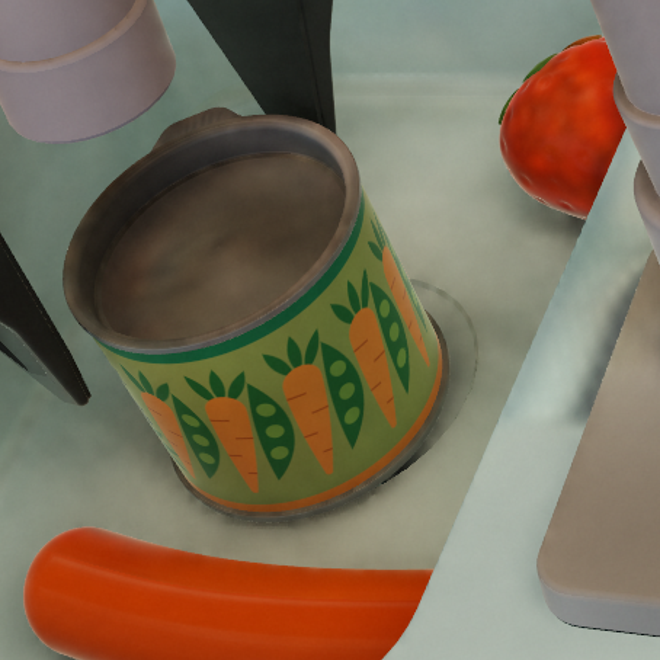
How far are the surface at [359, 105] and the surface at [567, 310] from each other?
Looks like 16.8cm.
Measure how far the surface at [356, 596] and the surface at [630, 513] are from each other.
They're about 7.6cm apart.
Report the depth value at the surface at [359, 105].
It's about 53.9cm away.
